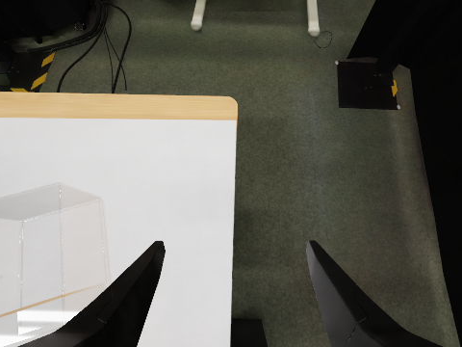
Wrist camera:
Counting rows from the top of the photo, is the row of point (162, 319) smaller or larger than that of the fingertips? larger
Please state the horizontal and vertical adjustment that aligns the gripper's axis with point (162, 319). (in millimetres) left 128 mm, down 287 mm
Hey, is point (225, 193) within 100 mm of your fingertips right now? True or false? false
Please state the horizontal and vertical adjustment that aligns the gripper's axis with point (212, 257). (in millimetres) left 50 mm, down 225 mm
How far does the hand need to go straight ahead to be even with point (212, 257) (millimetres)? approximately 169 mm
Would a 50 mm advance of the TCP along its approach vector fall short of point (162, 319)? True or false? true
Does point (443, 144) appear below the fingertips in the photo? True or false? false
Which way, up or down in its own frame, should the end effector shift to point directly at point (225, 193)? down
